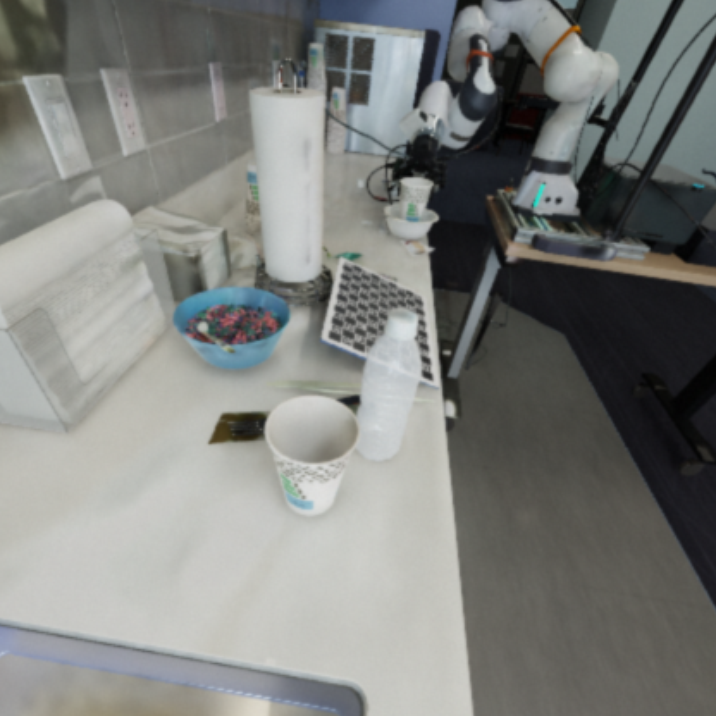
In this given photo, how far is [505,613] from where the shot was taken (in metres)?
1.08

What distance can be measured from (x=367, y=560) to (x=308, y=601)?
2.78 inches

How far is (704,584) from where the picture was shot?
1240 mm

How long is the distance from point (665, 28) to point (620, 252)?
632 millimetres

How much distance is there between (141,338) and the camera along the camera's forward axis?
574 millimetres

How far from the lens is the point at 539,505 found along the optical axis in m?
1.43

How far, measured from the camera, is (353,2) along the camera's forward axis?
7.000 ft

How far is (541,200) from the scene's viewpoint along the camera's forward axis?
135.4 cm

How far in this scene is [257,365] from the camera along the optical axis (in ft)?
1.93

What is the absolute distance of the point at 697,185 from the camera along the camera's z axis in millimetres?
1186

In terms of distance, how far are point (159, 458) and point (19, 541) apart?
14.6cm

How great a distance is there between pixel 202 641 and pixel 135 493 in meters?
0.18

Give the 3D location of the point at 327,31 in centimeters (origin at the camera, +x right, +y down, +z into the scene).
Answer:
(-13.9, -133.0, 181.3)

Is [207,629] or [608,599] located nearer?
[207,629]

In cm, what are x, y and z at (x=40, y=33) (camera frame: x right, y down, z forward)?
(-41.2, -40.3, 53.2)

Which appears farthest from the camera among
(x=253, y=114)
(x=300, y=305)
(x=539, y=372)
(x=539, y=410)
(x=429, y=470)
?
(x=539, y=372)

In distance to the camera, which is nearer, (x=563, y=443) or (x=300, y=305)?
(x=300, y=305)

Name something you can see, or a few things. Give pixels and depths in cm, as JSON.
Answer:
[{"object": "plastic water bottle", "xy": [393, 358], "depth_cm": 37.0}, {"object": "patterned paper cup", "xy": [327, 444], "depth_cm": 40.3}, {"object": "paper towel roll", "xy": [300, 260], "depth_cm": 72.9}]
